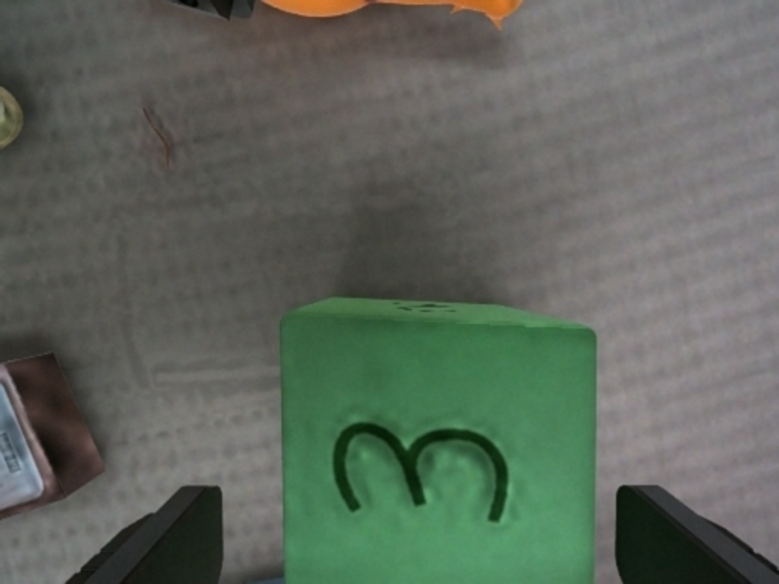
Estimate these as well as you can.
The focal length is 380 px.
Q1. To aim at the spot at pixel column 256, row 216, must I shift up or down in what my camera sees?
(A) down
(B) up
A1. (B) up

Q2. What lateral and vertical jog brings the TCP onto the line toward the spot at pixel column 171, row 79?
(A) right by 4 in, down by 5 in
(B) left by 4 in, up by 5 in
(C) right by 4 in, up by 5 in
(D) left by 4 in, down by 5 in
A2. (B) left by 4 in, up by 5 in

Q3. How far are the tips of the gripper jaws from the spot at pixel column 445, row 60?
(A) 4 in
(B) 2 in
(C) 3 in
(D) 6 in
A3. (D) 6 in

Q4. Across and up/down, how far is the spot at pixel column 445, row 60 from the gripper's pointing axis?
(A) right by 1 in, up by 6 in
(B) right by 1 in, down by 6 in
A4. (A) right by 1 in, up by 6 in

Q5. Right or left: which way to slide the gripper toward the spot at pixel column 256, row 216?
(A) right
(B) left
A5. (B) left

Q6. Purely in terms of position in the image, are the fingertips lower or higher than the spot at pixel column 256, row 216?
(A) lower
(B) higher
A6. (A) lower

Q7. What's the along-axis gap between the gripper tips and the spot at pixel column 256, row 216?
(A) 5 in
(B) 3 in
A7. (B) 3 in

